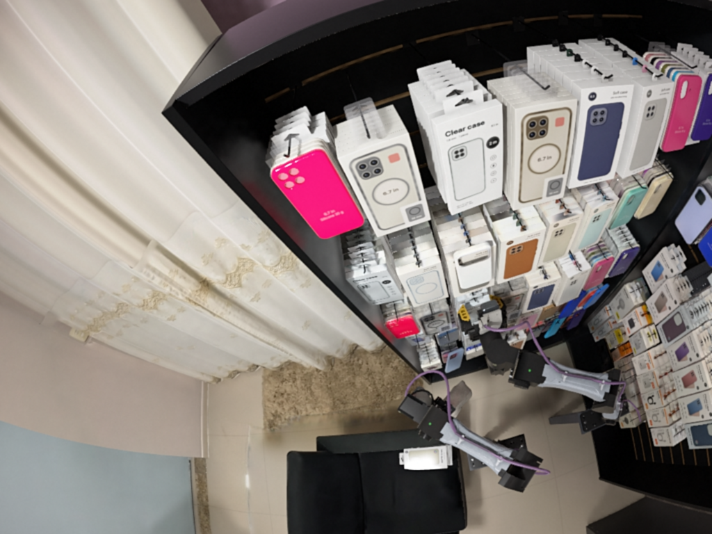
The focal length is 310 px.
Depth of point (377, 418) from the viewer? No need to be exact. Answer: Roughly 1.77 m
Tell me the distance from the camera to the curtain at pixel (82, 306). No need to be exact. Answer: Roughly 1.10 m
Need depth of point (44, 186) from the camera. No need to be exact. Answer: Roughly 0.50 m
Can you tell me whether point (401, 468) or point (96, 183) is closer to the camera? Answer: Point (96, 183)
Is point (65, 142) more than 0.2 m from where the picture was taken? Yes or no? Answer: Yes
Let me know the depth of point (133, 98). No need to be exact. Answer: Roughly 0.44 m
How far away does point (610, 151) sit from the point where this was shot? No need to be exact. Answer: Roughly 0.35 m
